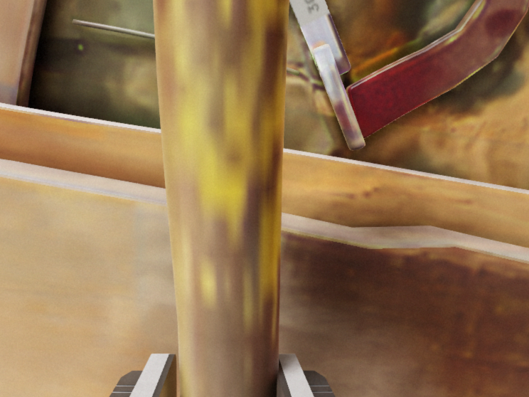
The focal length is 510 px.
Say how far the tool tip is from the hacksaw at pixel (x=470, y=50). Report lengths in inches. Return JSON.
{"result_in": 6.7}

